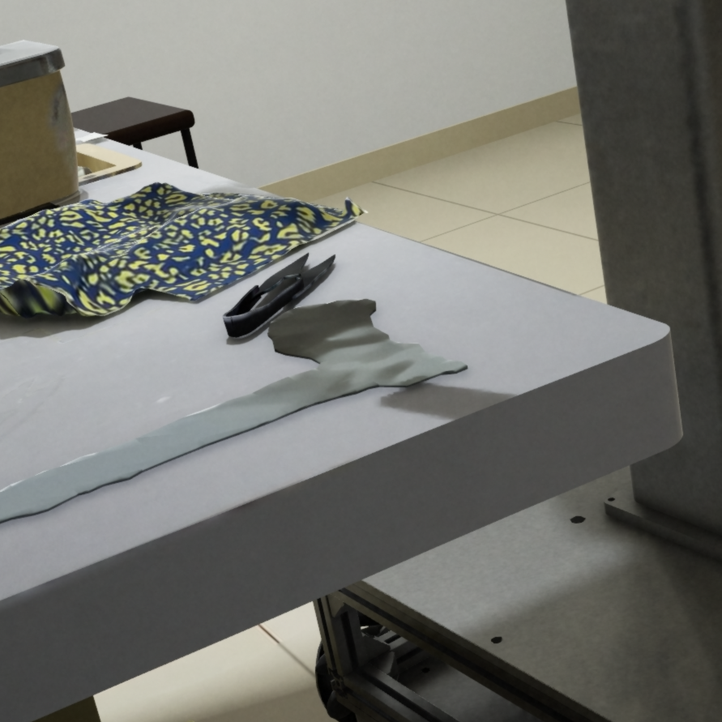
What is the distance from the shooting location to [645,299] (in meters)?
1.222

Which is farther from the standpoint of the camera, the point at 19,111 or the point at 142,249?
the point at 19,111

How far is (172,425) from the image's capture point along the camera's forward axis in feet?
1.959

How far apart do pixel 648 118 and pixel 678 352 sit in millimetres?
196

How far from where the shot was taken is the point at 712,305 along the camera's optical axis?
3.811 feet

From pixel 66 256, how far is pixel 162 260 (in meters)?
0.078

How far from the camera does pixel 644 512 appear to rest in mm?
1310

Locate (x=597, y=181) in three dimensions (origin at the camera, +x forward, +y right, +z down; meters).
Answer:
(1.219, 0.194, -0.147)

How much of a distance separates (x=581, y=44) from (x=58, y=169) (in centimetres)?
43.0

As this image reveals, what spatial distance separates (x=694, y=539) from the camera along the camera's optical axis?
125.4 centimetres

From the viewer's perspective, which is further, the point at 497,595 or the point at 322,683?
the point at 322,683

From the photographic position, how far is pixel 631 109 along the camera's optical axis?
1.156 m

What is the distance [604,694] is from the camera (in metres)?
1.093

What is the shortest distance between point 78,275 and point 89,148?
412mm

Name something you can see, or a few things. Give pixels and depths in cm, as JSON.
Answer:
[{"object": "fabric strip", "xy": [322, 339], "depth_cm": 65.7}, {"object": "tan tray", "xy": [89, 151], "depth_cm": 115.6}, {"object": "black thread snips", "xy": [241, 317], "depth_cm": 68.3}]

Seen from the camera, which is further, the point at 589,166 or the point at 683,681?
the point at 589,166

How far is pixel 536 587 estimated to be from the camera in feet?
4.104

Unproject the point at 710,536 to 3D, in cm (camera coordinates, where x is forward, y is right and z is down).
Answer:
(125.2, 29.3, 14.7)
